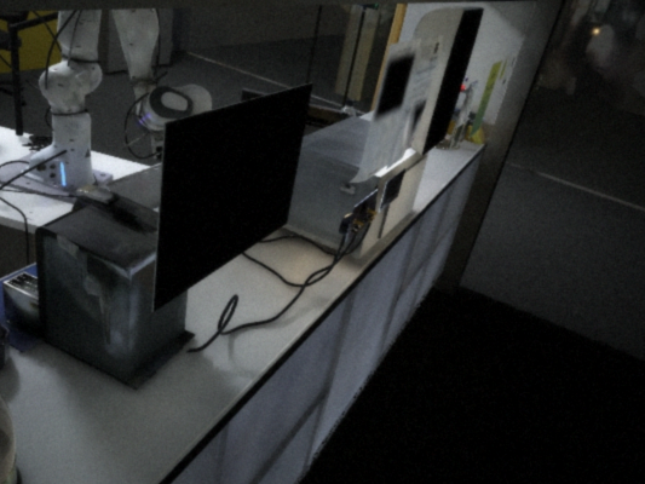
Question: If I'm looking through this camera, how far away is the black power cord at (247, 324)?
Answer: 120.7 centimeters

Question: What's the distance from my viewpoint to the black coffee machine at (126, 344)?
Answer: 96.8 centimeters

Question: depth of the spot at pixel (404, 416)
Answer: 234.6 centimeters

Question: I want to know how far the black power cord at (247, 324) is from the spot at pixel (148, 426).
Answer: 32.3 centimeters

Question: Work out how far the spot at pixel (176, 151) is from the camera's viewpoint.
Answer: 59.5 centimeters

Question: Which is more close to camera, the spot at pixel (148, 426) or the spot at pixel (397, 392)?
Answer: the spot at pixel (148, 426)

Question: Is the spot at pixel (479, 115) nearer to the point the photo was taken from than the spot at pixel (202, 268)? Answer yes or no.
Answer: no

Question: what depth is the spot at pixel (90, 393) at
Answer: 97.5 centimeters

